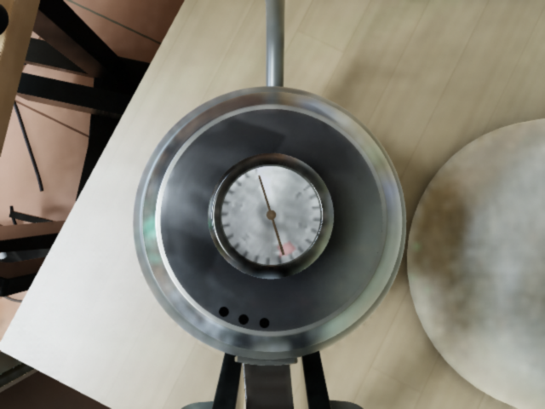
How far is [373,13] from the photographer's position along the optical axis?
0.895ft

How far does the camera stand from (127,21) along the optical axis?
1.210 m

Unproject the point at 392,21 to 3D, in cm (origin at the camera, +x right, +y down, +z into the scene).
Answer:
(8.2, -12.6, 27.2)

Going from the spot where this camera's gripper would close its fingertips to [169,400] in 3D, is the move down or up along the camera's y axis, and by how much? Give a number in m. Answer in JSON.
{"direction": "down", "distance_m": 0.062}

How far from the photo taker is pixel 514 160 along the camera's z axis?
0.708ft

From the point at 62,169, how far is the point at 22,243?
1.622 feet

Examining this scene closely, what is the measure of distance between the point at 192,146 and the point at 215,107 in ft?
0.053

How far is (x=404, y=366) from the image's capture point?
0.256 m

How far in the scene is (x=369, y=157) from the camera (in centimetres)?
12.0

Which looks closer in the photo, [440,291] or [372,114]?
[440,291]

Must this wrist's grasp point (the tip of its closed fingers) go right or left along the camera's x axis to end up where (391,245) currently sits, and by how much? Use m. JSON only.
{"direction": "right", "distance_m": 0.036}

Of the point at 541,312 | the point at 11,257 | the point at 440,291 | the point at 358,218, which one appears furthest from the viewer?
the point at 11,257

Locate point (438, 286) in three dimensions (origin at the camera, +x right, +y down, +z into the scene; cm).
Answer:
(9.5, 4.7, 22.6)

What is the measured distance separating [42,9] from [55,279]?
0.646 meters

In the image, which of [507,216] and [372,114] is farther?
[372,114]

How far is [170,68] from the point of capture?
0.273 m

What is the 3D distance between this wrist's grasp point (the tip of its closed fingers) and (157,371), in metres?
0.135

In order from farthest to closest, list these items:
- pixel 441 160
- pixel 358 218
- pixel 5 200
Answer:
1. pixel 5 200
2. pixel 441 160
3. pixel 358 218

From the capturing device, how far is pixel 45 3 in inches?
27.86

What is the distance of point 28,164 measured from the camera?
3.884 ft

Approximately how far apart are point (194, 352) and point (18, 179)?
1.175 m

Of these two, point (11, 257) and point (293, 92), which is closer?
point (293, 92)

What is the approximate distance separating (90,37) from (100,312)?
802mm

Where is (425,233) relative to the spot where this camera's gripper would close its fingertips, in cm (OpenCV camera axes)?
(9.4, -4.8, 8.7)

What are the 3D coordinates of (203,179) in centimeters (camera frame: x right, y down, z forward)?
(-2.1, -0.8, 12.0)

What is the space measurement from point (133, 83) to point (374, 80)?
0.937 meters

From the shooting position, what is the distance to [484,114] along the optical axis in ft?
0.874
